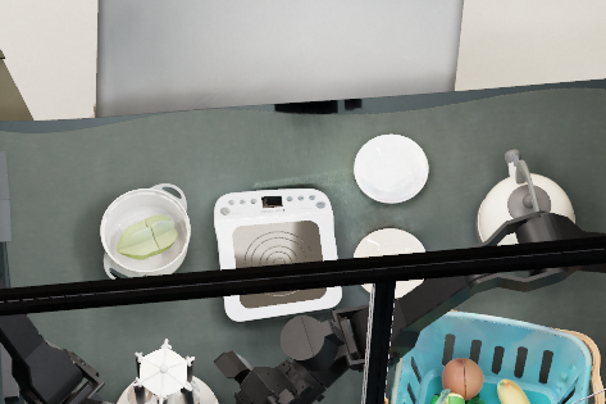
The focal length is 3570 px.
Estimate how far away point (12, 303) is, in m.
3.289
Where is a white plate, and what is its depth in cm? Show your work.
Pixel: (392, 172)
Opposite edges: (353, 169), (427, 169)
Size in the image = 427 - 353 = 74 px
Real size ~ 9.7 cm
Distance = focal length * real size / size in the image = 3570 * 9.7 / 74 = 468.0 cm
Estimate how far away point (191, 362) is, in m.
4.441
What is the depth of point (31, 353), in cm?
432.7
